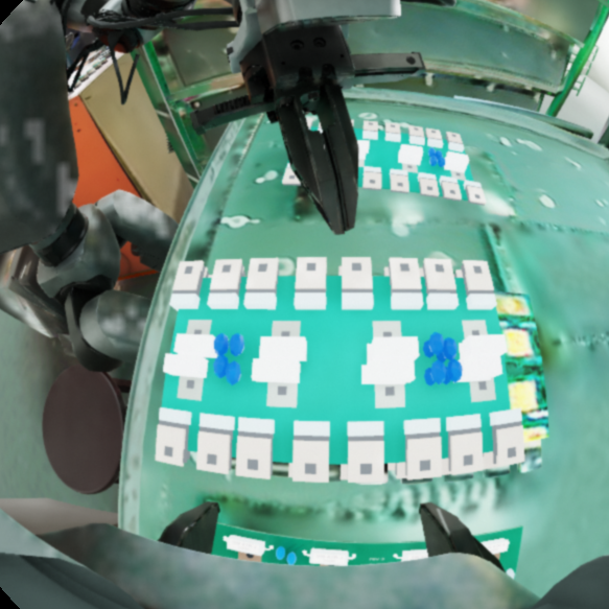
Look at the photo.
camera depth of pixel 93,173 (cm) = 62.6
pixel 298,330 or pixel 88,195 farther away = pixel 88,195
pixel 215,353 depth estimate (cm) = 13.5
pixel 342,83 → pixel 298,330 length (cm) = 12.6
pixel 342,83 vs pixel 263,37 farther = pixel 342,83
